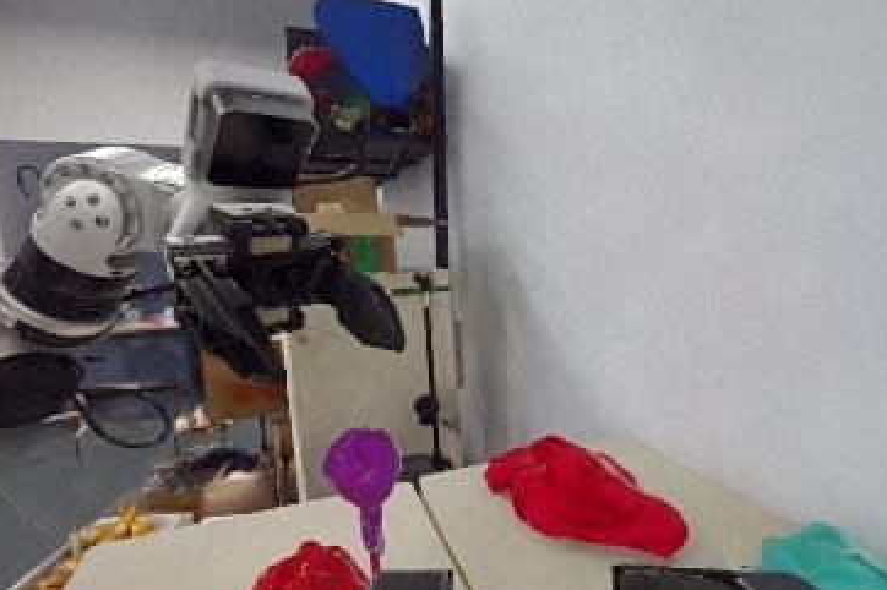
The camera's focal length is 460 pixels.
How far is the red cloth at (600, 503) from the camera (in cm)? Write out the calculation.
Physical span ≈ 26.6 cm
Edge pixels: (488, 462), (688, 536)
Apparent span = sqrt((688 - 488)^2 + (536 - 462)^2) = 213 px
Distance from the camera = focal length * physical span / apparent span = 460 * 26.6 / 213 = 57.4 cm
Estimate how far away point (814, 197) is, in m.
0.532
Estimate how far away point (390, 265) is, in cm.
111.2
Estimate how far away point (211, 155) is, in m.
0.191
